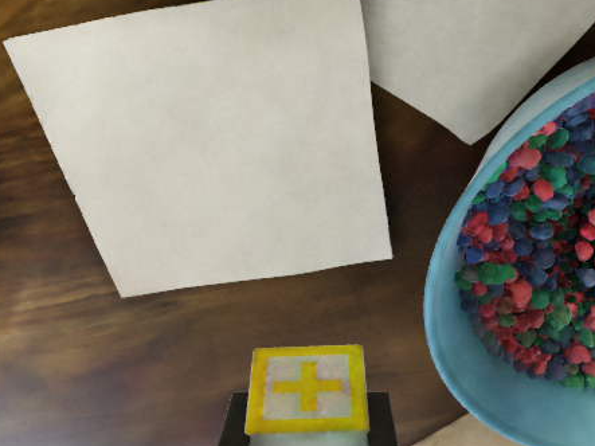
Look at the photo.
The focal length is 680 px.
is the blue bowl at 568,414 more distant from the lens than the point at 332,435 Yes
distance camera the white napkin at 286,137 Around 25.4 centimetres
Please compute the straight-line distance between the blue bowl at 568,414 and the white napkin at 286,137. Around 15.5 centimetres
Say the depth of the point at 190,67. Around 24.1 centimetres
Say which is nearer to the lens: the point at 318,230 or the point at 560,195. The point at 560,195
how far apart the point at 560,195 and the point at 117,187 Around 16.5 centimetres
